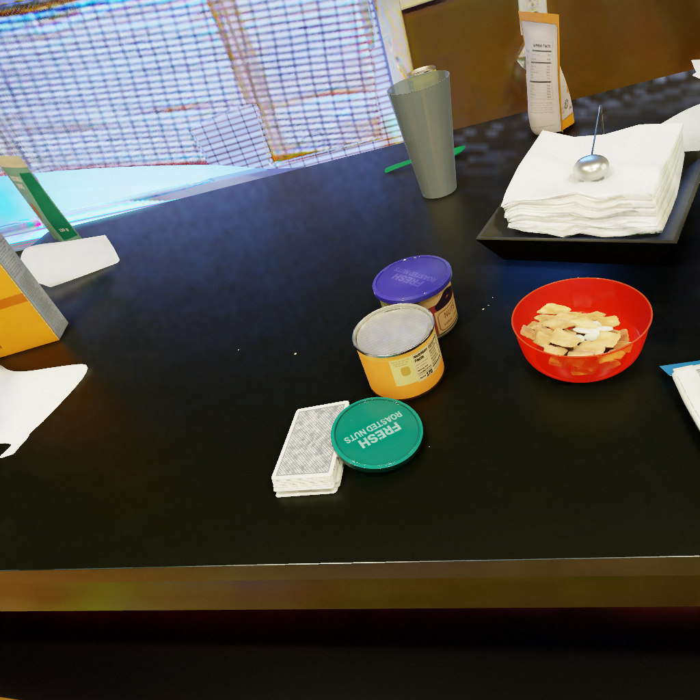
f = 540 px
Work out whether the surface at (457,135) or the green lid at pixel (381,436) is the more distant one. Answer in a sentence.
The surface at (457,135) is further.
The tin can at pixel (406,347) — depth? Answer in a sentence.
That's 20.3 in.
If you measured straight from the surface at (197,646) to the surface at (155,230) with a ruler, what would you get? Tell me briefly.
Looks like 32.8 in.
